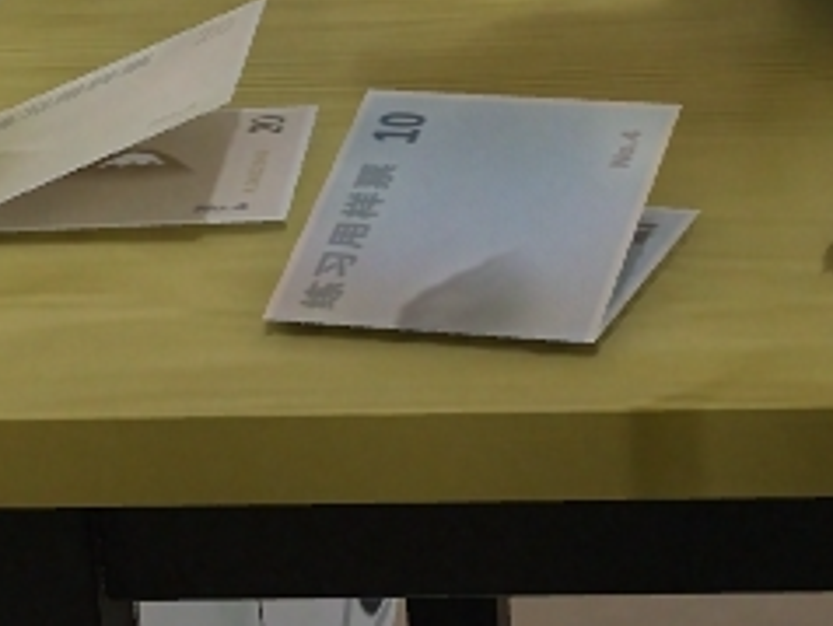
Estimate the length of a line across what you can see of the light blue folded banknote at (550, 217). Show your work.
Physical span ≈ 7.3 cm
Opposite edges: (315, 201), (685, 227)
Span in pixels = sqrt((685 - 315)^2 + (227 - 201)^2) = 371 px
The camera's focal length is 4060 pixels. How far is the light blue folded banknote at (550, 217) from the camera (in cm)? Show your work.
Distance = focal length * physical span / span in pixels = 4060 * 7.3 / 371 = 79.9 cm
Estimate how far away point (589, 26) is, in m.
0.934
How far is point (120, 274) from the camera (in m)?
0.799
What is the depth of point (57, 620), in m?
0.787
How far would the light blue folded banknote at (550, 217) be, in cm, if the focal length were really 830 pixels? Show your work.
Distance = focal length * physical span / span in pixels = 830 * 7.3 / 371 = 16.3 cm
